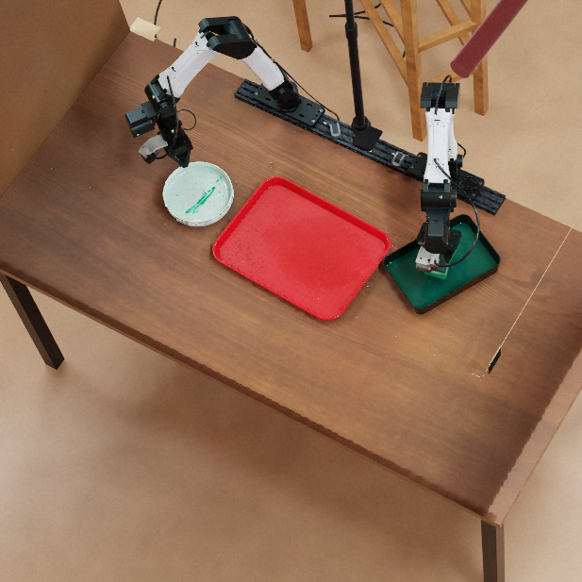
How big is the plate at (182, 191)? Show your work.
True size ≈ 18.3 cm
Opposite edges: (163, 192), (232, 192)
Apparent size = 232 − 163 = 69 px
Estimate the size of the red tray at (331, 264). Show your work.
True size ≈ 40.3 cm
Opposite edges: (238, 211), (365, 283)
Apparent size = √((365 − 238)² + (283 − 211)²) = 146 px
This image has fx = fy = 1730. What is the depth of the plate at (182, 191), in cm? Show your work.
Distance = focal length × true size / apparent size = 1730 × 18.3 / 69 = 458.8 cm
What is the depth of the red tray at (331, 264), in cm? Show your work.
Distance = focal length × true size / apparent size = 1730 × 40.3 / 146 = 477.5 cm
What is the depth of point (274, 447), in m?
5.145
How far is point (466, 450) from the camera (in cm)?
427.1
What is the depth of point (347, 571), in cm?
495.9
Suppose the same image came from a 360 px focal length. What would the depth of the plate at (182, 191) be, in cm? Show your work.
Distance = focal length × true size / apparent size = 360 × 18.3 / 69 = 95.5 cm
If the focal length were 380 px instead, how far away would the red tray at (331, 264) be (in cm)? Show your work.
Distance = focal length × true size / apparent size = 380 × 40.3 / 146 = 104.9 cm
